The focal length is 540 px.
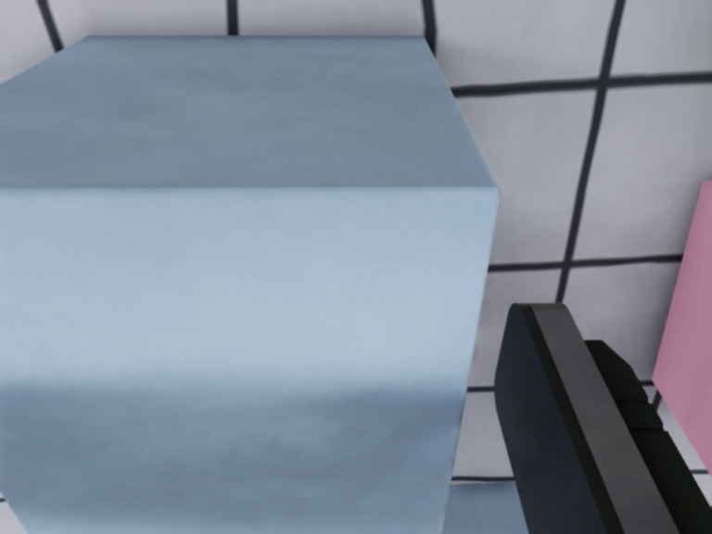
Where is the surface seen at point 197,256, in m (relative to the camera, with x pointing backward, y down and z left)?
(-0.059, -0.001, 0.017)

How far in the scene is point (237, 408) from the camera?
7.3cm

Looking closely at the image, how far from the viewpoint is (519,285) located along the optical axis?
14.9cm

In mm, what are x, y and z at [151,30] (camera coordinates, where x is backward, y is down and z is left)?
(-111, -49, 42)

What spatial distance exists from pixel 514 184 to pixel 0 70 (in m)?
0.117

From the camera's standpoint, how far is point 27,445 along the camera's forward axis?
77 mm

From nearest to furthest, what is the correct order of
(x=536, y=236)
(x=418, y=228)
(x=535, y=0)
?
1. (x=418, y=228)
2. (x=535, y=0)
3. (x=536, y=236)

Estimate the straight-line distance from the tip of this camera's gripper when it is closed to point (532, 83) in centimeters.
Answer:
8.1

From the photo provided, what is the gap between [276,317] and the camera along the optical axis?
6.4cm

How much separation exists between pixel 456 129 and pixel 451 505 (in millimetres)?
166

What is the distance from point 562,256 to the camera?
0.143 metres

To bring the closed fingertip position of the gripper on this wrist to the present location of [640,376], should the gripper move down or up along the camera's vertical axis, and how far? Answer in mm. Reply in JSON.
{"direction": "down", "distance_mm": 25}

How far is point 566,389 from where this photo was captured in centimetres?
6.3

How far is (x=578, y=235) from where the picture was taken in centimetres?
14.0

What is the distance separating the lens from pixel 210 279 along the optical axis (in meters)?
0.060

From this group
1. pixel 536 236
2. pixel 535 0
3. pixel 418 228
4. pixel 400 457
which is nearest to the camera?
pixel 418 228

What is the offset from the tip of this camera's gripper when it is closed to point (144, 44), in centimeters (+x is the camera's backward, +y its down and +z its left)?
(-1.5, -5.2, 2.1)

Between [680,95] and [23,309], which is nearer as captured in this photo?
[23,309]

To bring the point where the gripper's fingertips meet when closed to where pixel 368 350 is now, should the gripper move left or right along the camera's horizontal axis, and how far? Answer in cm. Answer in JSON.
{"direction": "right", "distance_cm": 2.1}

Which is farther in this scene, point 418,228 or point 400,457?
point 400,457

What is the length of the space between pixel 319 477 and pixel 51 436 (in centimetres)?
3.8

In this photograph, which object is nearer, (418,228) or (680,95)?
(418,228)

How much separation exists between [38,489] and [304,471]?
0.041m

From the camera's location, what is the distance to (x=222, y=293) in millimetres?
61

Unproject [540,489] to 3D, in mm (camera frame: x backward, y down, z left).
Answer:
(-67, 28, -23)

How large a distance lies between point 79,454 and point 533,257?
11.3cm

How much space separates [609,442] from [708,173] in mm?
101
